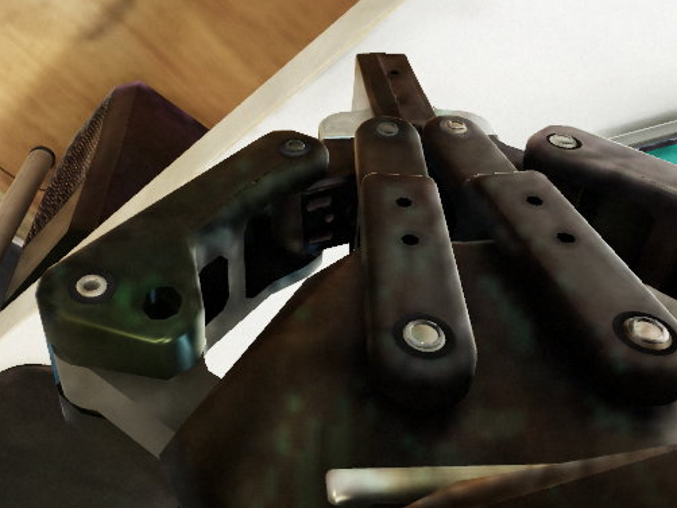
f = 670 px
Q1. Point (244, 295) is how far from the camera?
(1) 3.3 centimetres
(2) 11.9 centimetres
(3) 6.2 centimetres
A1. (2)

Q2. Point (159, 367) or point (269, 93): which one is farther away from the camera?
(1) point (269, 93)
(2) point (159, 367)
A2. (1)

Q3. Give me the range from the camera to point (422, 415).
(1) 8.0 centimetres
(2) 5.6 centimetres
(3) 11.5 centimetres
(4) 16.5 centimetres
A3. (1)

Q4. Not the pixel distance, the real one: how far is point (159, 367) from point (118, 399)?
A4. 0.8 centimetres

Q5. Please report the distance between the lens and point (118, 399).
(1) 8.8 centimetres
(2) 3.2 centimetres
(3) 5.3 centimetres
(4) 1.9 centimetres
A5. (1)

